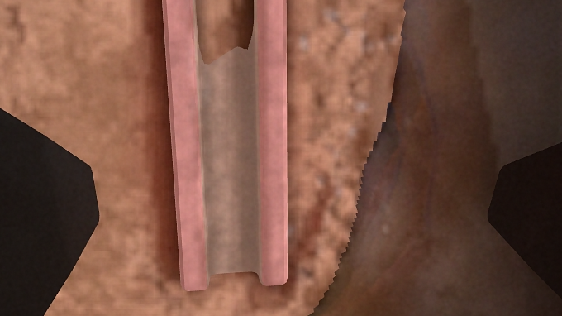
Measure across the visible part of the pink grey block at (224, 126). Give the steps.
Physical span ≈ 4.5 cm
Edges: (170, 127), (286, 125)
Apparent span = √((286 - 170)² + (127 - 125)²) = 116 px
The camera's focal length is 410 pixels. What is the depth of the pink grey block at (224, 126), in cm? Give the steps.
Depth = focal length × physical span / apparent span = 410 × 4.5 / 116 = 15.9 cm
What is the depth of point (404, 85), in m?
0.18
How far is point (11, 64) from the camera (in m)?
0.15
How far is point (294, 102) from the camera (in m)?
0.17
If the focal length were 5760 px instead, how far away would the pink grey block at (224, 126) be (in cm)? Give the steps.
Depth = focal length × physical span / apparent span = 5760 × 4.5 / 116 = 223.4 cm
